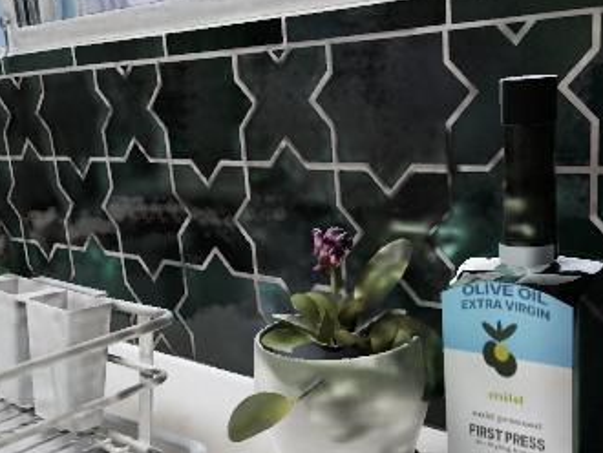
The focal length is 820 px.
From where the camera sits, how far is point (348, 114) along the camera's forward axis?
0.654 m

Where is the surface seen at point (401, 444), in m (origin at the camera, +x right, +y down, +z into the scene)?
(0.063, 0.139, 0.511)

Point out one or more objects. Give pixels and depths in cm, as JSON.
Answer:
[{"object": "green plant", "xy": [317, 375], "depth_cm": 48.8}, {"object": "dish drying rack", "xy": [145, 442], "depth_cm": 59.6}]

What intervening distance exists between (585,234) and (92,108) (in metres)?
0.552

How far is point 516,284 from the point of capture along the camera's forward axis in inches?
18.30

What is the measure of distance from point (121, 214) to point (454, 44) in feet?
1.470

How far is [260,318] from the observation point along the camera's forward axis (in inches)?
30.43

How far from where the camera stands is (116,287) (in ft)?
3.043

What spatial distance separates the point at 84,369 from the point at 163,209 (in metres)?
0.271

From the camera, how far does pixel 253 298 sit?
2.539 feet

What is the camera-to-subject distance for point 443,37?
58.4 centimetres

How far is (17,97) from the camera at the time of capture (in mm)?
983

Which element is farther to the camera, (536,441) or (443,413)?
(443,413)

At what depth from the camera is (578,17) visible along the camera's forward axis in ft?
1.702

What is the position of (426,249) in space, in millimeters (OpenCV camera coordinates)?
(95, 19, 629)

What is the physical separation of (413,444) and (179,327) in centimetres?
39.2
